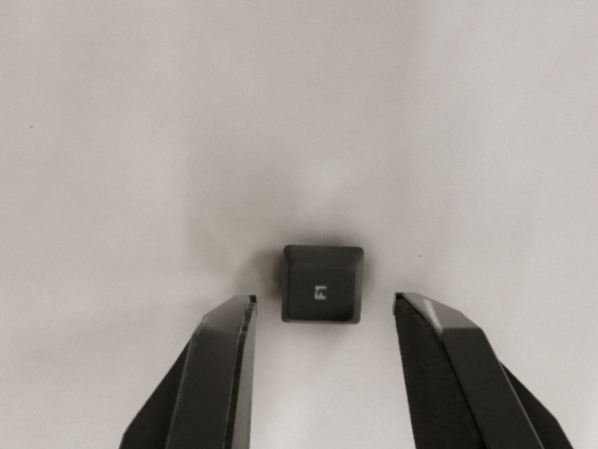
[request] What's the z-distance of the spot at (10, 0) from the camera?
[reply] 10.9 centimeters
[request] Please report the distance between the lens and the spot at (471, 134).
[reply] 11.5 centimeters
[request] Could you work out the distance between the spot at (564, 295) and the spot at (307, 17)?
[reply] 9.0 centimeters
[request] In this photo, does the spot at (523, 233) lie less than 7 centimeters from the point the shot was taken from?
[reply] no
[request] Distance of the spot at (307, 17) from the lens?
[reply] 11.0 centimeters
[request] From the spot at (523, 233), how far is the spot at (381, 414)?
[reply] 5.7 centimeters
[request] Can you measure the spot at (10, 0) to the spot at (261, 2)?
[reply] 5.3 centimeters
